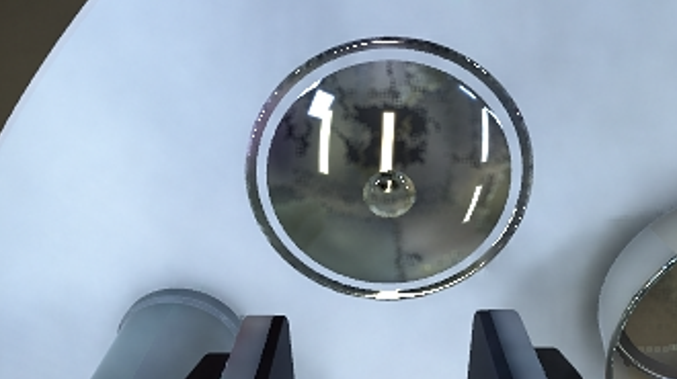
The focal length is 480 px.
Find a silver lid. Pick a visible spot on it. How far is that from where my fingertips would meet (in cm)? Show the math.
Where the fingertips would meet: at (381, 349), depth ≈ 8.3 cm
Silver lid: at (355, 207), depth ≈ 14.7 cm
Forward = object depth − fingertip depth = 14.7 − 8.3 = 6.4 cm
Right of the fingertips ≈ -0.7 cm
Down from the fingertips ≈ -1.9 cm
Total distance = √(forward² + right² + down²) = √(6.4² + (-0.7)² + (-1.9)²) = 6.7 cm
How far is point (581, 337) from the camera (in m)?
0.176
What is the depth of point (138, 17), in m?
0.134
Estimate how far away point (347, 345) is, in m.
0.178
